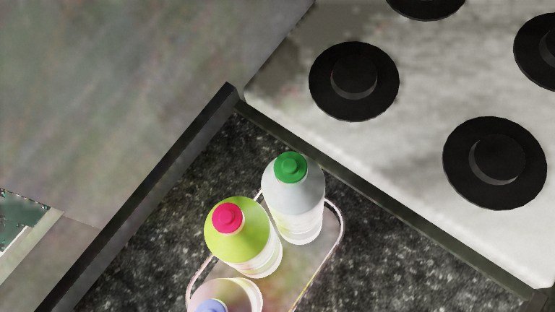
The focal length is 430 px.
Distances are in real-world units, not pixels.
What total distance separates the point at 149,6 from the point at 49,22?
0.118 m

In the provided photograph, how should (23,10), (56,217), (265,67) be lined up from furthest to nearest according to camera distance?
(265,67) → (56,217) → (23,10)

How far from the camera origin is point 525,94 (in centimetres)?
68.7

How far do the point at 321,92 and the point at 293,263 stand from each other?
0.280 m

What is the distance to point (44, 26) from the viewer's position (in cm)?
37.5

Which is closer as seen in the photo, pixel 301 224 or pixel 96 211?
pixel 301 224

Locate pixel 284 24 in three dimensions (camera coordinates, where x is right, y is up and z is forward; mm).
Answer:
(12, 235, 771)

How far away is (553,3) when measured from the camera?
0.736m

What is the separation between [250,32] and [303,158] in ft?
1.149

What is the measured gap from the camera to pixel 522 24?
0.728 metres

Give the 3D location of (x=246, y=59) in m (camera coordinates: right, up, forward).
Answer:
(-0.053, 0.162, 0.724)

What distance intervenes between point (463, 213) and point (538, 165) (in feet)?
0.442

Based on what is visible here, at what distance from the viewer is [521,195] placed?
0.629m

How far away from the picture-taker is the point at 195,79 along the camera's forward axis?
62.6 centimetres

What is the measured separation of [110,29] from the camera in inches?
17.32

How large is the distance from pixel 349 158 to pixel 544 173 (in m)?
0.284

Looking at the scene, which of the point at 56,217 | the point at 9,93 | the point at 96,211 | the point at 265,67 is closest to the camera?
the point at 9,93

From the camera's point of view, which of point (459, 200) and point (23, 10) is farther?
point (459, 200)

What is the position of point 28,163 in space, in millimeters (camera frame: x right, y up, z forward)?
(-258, -8, 448)

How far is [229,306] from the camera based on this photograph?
42.5cm

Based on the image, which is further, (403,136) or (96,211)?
(403,136)

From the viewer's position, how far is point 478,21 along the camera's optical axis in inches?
29.06

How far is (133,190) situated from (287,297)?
28.1 cm
